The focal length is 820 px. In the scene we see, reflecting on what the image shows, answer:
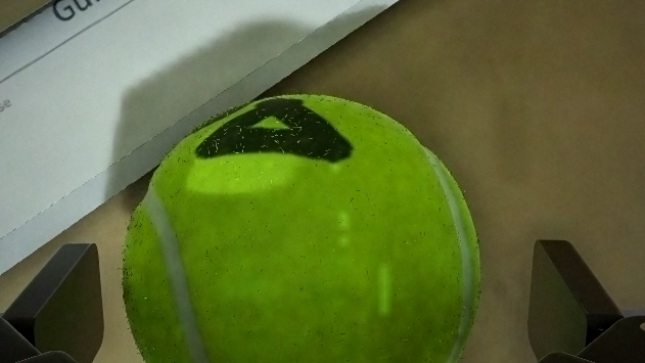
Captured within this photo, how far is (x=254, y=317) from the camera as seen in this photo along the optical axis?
0.126m

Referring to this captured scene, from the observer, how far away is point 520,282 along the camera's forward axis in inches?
7.48

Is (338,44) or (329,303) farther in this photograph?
(338,44)

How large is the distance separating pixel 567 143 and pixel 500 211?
23 millimetres

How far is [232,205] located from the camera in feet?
0.426

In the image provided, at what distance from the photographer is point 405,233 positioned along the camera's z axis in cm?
13.1

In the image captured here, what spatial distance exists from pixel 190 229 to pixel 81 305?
35mm

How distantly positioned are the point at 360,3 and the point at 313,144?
69 millimetres

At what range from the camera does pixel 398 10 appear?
200 mm

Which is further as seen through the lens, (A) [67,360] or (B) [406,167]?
(B) [406,167]

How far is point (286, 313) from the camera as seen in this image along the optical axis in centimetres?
12.5

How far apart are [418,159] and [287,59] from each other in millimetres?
61

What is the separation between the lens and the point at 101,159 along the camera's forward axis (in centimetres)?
19.0

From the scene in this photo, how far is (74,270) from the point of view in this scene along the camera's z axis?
0.485 ft

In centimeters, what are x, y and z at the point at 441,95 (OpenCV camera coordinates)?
(2.8, -2.1, 19.7)

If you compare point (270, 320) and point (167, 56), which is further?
point (167, 56)

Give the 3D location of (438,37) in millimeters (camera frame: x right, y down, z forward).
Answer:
(28, -35, 199)

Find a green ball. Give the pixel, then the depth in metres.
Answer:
[226,256], 0.128 metres
